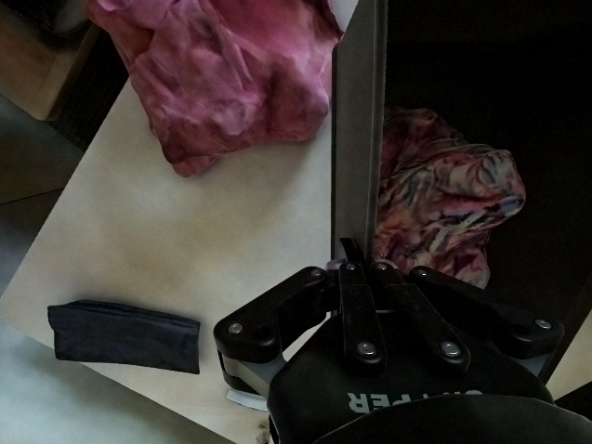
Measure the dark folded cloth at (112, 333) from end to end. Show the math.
True size ≈ 25.5 cm
Endpoints: (51, 327), (197, 342)
Size in pixels = √((197 - 51)² + (342 - 327)²) = 147 px
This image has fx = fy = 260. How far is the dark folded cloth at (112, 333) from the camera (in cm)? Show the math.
Distance from the camera = focal length · true size / size in pixels = 260 · 25.5 / 147 = 45.1 cm
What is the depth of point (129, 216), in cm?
39.8
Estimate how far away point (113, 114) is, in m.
0.337
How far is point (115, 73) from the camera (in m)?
1.092
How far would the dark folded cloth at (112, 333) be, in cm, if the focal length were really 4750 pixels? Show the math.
Distance from the camera = focal length · true size / size in pixels = 4750 · 25.5 / 147 = 824.0 cm
